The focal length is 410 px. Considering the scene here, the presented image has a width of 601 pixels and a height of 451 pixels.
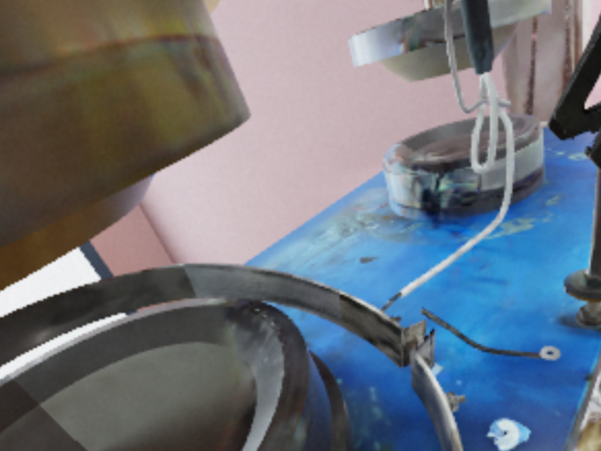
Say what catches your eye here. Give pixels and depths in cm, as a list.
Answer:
- metal stud (579, 283): 23.6 cm
- press die (412, 44): 40.9 cm

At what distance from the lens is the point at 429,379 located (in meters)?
0.18

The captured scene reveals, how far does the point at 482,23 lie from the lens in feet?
0.95

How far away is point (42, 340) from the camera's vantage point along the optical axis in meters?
0.29

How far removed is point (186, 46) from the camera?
0.13 meters

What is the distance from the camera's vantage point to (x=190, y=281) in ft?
1.00

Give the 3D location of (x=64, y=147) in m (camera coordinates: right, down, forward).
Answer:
(-0.043, -0.012, 0.093)

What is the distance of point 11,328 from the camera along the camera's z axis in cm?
27.7

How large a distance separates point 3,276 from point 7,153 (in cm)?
5.8

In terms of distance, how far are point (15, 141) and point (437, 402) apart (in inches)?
7.09

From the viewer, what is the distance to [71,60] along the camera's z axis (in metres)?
0.10

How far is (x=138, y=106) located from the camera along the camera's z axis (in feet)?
0.36

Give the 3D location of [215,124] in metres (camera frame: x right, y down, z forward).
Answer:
(-0.021, -0.025, 0.134)
